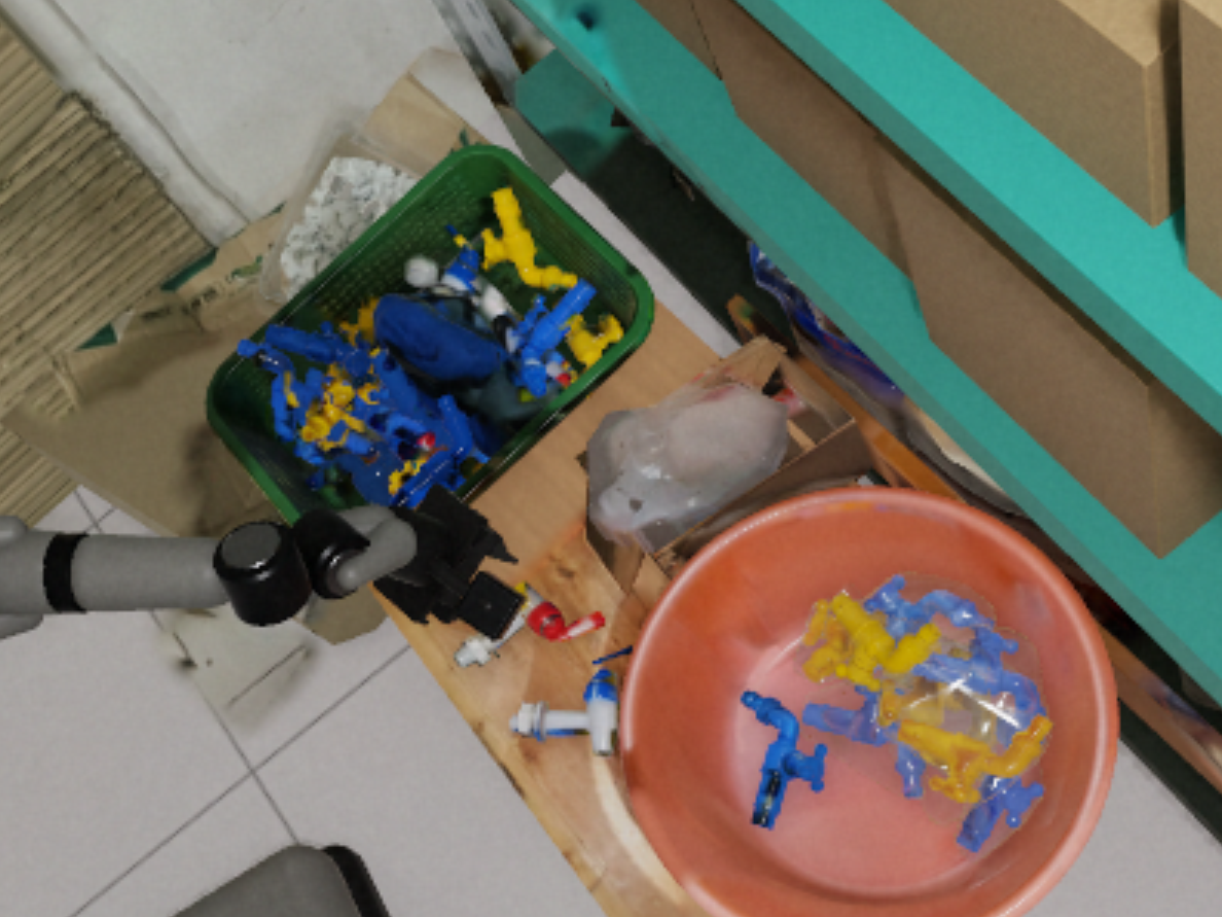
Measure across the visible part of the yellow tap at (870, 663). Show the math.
Physical size ≈ 6.3 cm
Edge pixels: (859, 688), (891, 617)
Size in pixels = √((891 - 859)² + (688 - 617)²) = 78 px
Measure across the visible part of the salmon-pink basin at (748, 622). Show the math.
Physical size ≈ 37.5 cm
Edge pixels: (694, 901), (1042, 552)
Size in pixels = √((1042 - 694)² + (901 - 552)²) = 493 px
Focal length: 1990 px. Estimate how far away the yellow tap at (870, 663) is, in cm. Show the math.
Distance = focal length · physical size / size in pixels = 1990 · 6.3 / 78 = 160.7 cm
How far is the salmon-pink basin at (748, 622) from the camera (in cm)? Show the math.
Distance = focal length · physical size / size in pixels = 1990 · 37.5 / 493 = 151.4 cm
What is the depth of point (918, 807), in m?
1.580
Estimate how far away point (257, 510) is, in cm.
211.8
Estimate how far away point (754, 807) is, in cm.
161.2
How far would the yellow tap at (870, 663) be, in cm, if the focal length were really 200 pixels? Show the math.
Distance = focal length · physical size / size in pixels = 200 · 6.3 / 78 = 16.2 cm
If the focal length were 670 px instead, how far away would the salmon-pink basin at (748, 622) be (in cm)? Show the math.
Distance = focal length · physical size / size in pixels = 670 · 37.5 / 493 = 51.0 cm
